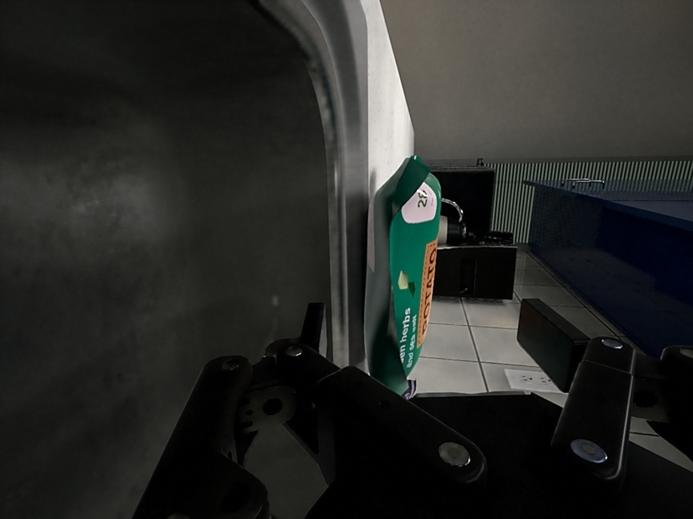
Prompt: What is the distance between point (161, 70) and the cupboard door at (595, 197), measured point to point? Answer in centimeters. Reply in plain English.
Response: From point (161, 70) to the cupboard door at (595, 197) it is 127.0 centimeters.

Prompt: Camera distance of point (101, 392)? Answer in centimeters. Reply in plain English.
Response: Relative to the camera, point (101, 392) sits at a depth of 19.0 centimeters.

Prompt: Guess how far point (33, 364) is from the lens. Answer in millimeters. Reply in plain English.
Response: From the viewpoint of this photo, point (33, 364) is 157 millimeters away.

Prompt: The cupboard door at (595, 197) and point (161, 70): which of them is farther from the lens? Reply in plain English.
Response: Looking at the cupboard door at (595, 197) and point (161, 70), the one further back is the cupboard door at (595, 197).

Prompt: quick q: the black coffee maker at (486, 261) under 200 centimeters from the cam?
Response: yes

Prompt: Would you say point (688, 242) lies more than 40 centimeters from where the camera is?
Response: yes

